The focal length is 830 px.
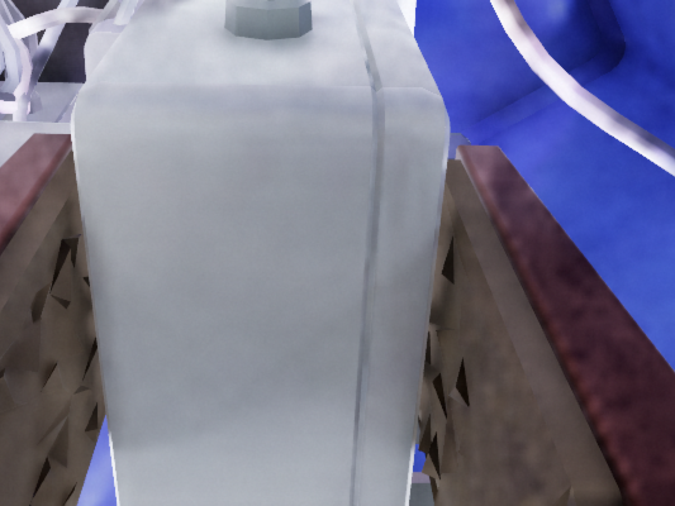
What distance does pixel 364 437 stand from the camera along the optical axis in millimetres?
66

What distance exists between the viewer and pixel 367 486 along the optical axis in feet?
0.22

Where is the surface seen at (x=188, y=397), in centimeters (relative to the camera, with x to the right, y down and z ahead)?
(-1.1, 1.1, 6.3)

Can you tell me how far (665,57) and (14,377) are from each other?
0.450 feet

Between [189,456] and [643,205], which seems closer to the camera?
[189,456]

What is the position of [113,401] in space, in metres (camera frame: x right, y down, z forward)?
(-0.017, 0.011, 0.064)

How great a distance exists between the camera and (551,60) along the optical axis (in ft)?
0.31

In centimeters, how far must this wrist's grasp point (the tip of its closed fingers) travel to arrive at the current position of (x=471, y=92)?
11.1

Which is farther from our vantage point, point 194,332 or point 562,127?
point 562,127

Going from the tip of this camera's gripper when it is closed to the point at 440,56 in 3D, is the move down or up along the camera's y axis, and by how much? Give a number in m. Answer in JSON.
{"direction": "up", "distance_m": 0.041}

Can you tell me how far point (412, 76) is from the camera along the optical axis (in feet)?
0.19

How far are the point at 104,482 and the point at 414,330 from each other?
115mm

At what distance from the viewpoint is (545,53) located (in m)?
0.09

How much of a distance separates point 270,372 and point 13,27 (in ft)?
0.31

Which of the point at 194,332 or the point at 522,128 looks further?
the point at 522,128

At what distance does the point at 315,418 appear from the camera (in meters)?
0.07

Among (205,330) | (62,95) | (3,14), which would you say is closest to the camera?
(205,330)

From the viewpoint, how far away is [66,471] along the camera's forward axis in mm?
57

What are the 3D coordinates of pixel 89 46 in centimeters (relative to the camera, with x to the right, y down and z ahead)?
(-3.8, -3.2, 12.7)

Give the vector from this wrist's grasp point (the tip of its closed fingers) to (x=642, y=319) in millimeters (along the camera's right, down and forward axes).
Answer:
(50, 8, 47)

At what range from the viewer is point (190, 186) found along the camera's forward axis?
2.15 inches

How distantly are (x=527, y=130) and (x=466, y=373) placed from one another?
123 mm

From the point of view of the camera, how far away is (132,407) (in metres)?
0.06

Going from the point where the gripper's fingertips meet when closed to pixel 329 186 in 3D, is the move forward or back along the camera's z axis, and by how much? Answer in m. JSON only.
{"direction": "back", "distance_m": 0.017}

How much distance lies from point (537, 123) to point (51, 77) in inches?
3.86

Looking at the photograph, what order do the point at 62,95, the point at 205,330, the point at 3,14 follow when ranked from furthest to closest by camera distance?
the point at 62,95
the point at 3,14
the point at 205,330

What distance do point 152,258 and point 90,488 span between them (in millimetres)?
116
